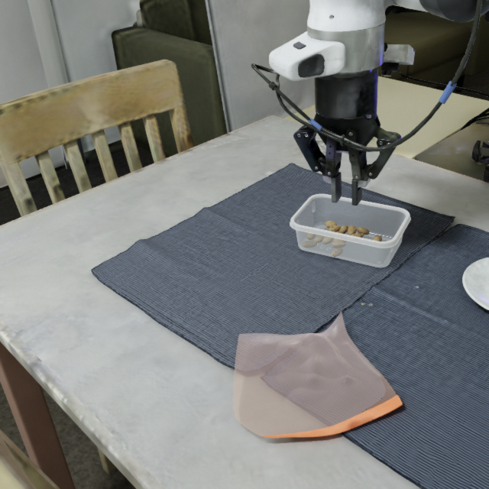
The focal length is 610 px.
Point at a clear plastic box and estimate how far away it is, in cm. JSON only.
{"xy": [366, 212], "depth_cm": 90.3}
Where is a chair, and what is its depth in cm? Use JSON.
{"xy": [121, 105], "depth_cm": 125.7}
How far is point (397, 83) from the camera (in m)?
2.39
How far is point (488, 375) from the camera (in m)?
0.66
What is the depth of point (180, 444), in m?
0.61
